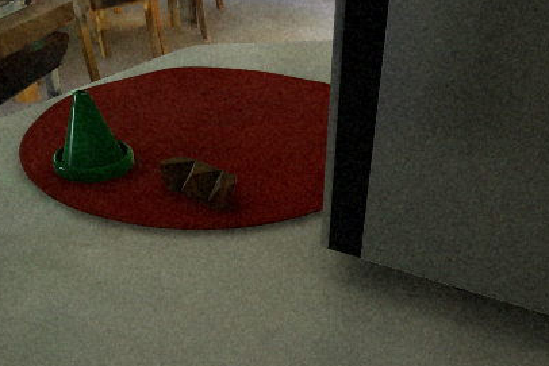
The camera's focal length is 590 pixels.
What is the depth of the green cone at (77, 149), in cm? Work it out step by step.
True size: about 6.0 cm
Opposite edges: (54, 167), (108, 126)
Size in pixels = sqrt((108 - 54)^2 + (167 - 126)^2) = 68 px
Distance from the camera = focal length * true size / size in pixels = 590 * 6.0 / 68 = 52.1 cm
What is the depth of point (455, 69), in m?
0.310
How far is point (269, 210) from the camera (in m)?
0.500
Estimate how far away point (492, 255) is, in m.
0.361
